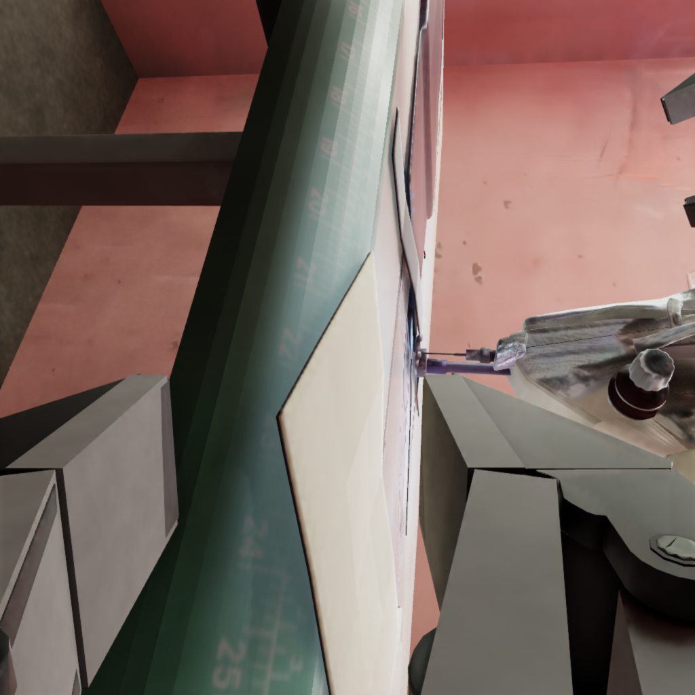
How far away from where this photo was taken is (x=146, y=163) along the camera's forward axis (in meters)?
0.536

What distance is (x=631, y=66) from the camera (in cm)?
121.8

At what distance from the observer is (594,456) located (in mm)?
65

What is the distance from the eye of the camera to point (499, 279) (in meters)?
1.002

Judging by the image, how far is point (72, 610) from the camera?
0.065 metres

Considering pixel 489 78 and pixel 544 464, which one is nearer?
pixel 544 464

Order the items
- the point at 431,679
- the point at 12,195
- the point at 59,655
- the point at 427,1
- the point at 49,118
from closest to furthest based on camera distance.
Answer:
the point at 431,679 → the point at 59,655 → the point at 427,1 → the point at 12,195 → the point at 49,118

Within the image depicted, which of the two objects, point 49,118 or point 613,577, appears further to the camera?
point 49,118

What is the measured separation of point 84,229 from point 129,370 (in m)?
0.371

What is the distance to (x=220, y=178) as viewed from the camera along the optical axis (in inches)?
21.28

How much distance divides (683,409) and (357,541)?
0.686 feet

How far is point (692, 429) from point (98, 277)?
1.071m

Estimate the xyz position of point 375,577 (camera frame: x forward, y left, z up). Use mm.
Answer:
(198, -10, -78)

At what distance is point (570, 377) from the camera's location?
322mm

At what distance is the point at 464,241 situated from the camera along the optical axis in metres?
1.052

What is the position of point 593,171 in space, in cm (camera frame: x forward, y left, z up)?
(109.3, -46.0, 32.9)

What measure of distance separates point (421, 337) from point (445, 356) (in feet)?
1.968

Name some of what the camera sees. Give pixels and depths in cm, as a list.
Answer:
- machine tension knob (647, 372): 27.1 cm
- flat strip (411, 254): 29.8 cm
- dark fabric panel (417, 186): 34.6 cm
